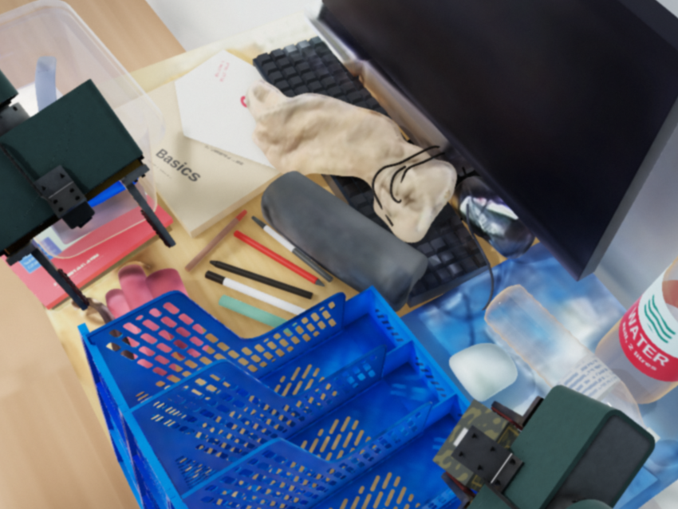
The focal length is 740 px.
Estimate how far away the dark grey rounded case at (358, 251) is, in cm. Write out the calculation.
True size ≈ 22.1 cm
Endpoints: (265, 189), (412, 287)
Size in the image = √((412 - 265)² + (287 - 189)²) = 177 px
Distance from the camera = focal length · true size / size in the image = 740 · 22.1 / 177 = 92.4 cm
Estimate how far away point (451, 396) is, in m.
0.804
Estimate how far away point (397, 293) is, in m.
0.863
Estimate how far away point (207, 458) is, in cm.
72.4
